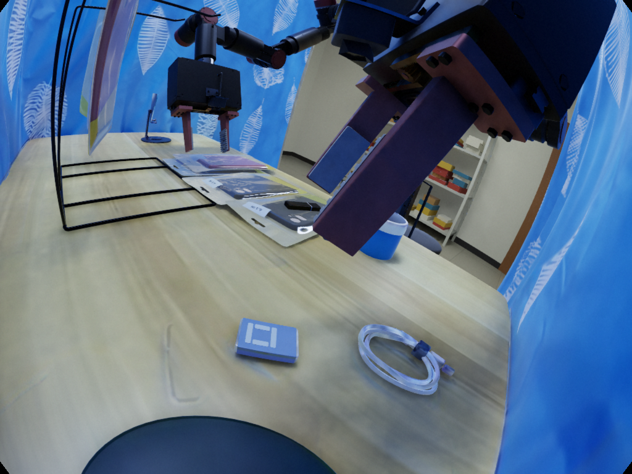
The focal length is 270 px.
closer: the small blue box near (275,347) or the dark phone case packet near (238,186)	The small blue box
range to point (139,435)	7.6 cm
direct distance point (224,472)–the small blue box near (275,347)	9.3 cm
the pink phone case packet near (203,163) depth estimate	48.0 cm
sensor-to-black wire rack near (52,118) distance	14.0 cm
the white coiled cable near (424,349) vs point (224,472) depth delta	12.2 cm
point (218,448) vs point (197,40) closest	Point (218,448)
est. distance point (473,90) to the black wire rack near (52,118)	30.4 cm
